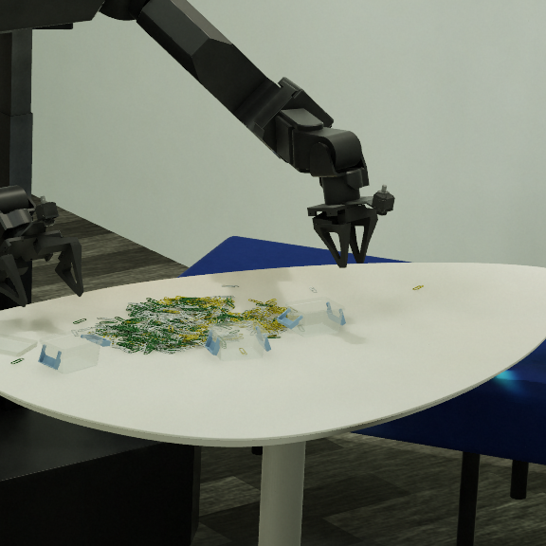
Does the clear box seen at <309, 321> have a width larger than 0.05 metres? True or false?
true
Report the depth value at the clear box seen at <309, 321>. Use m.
4.49 metres
